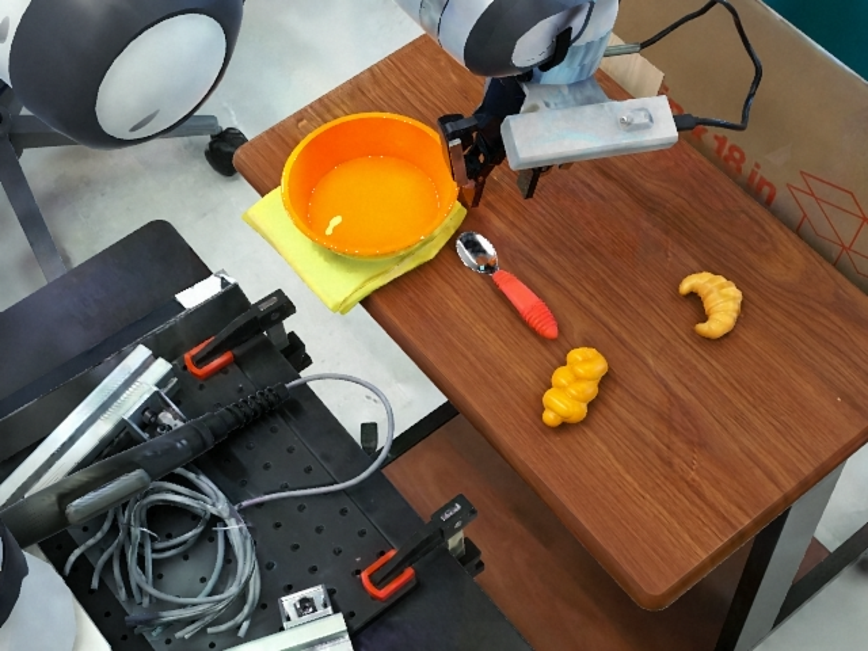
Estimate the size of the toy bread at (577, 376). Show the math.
Actual size ≈ 7.8 cm
Edges: (553, 427), (592, 348)
Size in pixels = √((592 - 553)² + (427 - 348)²) = 88 px
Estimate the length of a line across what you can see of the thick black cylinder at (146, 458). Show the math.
Actual size ≈ 3.3 cm
Edges: (140, 444), (156, 479)
Size in pixels = √((156 - 140)² + (479 - 444)²) = 38 px
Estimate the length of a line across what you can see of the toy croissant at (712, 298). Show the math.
Actual size ≈ 6.0 cm
Edges: (701, 272), (727, 332)
Size in pixels = √((727 - 701)² + (332 - 272)²) = 65 px
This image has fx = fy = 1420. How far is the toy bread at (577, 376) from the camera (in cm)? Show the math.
Distance from the camera = focal length · actual size / size in pixels = 1420 · 7.8 / 88 = 125.9 cm
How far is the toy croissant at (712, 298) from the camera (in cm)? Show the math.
Distance from the camera = focal length · actual size / size in pixels = 1420 · 6.0 / 65 = 131.1 cm
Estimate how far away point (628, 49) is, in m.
1.12
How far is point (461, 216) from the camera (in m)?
1.31
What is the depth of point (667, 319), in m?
1.25
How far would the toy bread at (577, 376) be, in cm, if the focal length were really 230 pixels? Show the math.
Distance from the camera = focal length · actual size / size in pixels = 230 · 7.8 / 88 = 20.4 cm
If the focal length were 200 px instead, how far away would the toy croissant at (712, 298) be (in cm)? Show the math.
Distance from the camera = focal length · actual size / size in pixels = 200 · 6.0 / 65 = 18.5 cm
